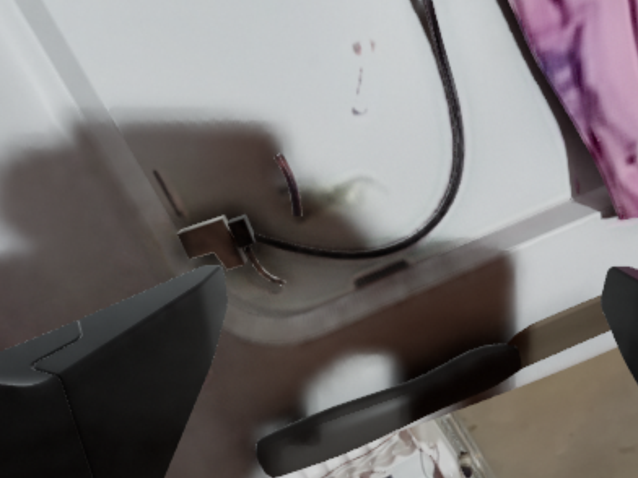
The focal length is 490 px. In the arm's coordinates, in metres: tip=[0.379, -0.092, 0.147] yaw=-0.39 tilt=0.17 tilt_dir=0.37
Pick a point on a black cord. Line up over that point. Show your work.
Black cord: at (204, 243)
Where the gripper would land: (373, 210)
Gap right in the image ~ -0.062 m
Gap up in the image ~ -0.008 m
Image right, in the arm's axes = (cos(yaw), sin(yaw)) = (cos(-0.39), sin(-0.39)) = (0.925, -0.380)
Image up, in the arm's axes = (-sin(yaw), cos(yaw)) = (0.380, 0.925)
Move = gap right * image right + gap up * image up = -0.062 * (0.925, -0.380) + (-0.008) * (0.380, 0.925) = (-0.060, 0.016) m
Goal = tip + move = (0.379, -0.092) + (-0.060, 0.016) = (0.319, -0.076) m
Length of the move = sqrt((-0.060)**2 + 0.016**2) = 0.062 m
Lined up before the move (within 0.02 m)? 0.062 >= 0.02, so no
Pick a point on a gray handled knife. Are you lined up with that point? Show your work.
Gray handled knife: at (324, 441)
Where the gripper would land: (373, 210)
Gap right in the image ~ -0.022 m
Gap up in the image ~ -0.078 m
Image right, in the arm's axes = (cos(yaw), sin(yaw)) = (cos(-0.39), sin(-0.39)) = (0.925, -0.380)
Image up, in the arm's axes = (-sin(yaw), cos(yaw)) = (0.380, 0.925)
Move = gap right * image right + gap up * image up = -0.022 * (0.925, -0.380) + (-0.078) * (0.380, 0.925) = (-0.050, -0.064) m
Goal = tip + move = (0.379, -0.092) + (-0.050, -0.064) = (0.329, -0.156) m
Length of the move = sqrt((-0.050)**2 + (-0.064)**2) = 0.081 m
Lined up (within 0.02 m)? 0.081 >= 0.02, so no
